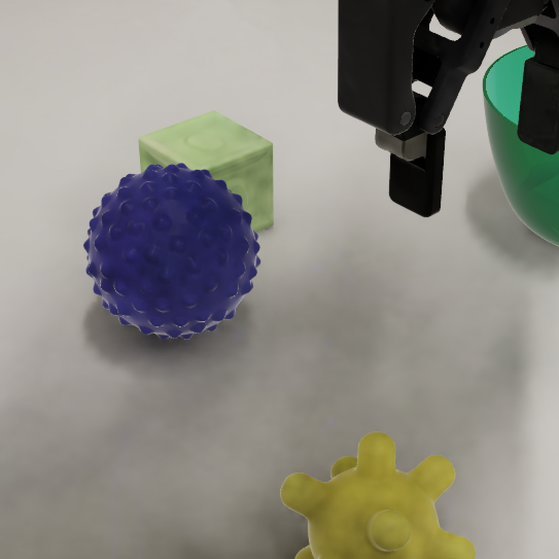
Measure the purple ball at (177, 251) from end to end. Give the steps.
True size ≈ 8.3 cm
Opposite edges: (89, 226), (256, 275)
Apparent size = √((256 − 89)² + (275 − 226)²) = 174 px
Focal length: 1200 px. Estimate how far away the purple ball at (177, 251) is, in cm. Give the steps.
Depth = focal length × true size ÷ apparent size = 1200 × 8.3 ÷ 174 = 57.2 cm
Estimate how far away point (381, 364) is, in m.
0.592
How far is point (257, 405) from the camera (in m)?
0.566
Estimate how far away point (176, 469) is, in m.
0.529
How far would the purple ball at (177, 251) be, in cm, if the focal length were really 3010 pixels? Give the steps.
Depth = focal length × true size ÷ apparent size = 3010 × 8.3 ÷ 174 = 143.6 cm
